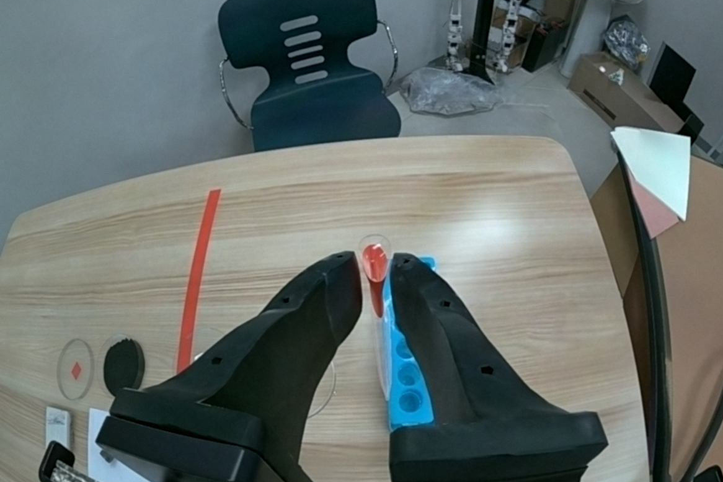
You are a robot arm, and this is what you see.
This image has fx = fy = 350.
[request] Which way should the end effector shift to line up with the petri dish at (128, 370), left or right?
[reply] left
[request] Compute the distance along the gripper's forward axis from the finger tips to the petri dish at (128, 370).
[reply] 3.1 inches
